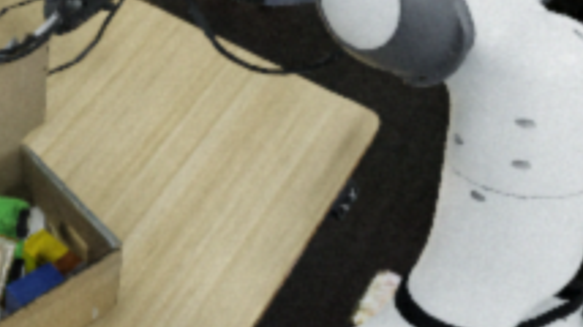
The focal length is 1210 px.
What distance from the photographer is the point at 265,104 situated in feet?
4.74

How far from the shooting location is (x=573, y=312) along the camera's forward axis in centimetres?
93.3

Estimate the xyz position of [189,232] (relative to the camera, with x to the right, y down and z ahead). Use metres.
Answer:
(-0.110, 0.074, 1.301)

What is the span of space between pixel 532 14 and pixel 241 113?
0.64m

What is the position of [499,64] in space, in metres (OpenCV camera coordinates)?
(0.139, -0.067, 0.816)

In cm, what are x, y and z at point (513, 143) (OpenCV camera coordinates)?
(14.9, -1.4, 82.4)

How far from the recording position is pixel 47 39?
1058mm

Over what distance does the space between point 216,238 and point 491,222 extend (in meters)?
0.50

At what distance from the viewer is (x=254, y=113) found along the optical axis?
1431mm

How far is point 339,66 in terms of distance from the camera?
287.2cm

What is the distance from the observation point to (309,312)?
2407mm

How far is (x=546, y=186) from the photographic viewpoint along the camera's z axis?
2.735 ft

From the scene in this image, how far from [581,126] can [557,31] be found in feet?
0.22

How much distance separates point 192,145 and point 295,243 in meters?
0.17

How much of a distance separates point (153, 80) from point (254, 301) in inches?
12.76

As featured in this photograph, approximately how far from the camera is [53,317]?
112.8 cm

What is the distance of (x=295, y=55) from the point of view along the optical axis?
287.0 centimetres

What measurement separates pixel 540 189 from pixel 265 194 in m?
0.56
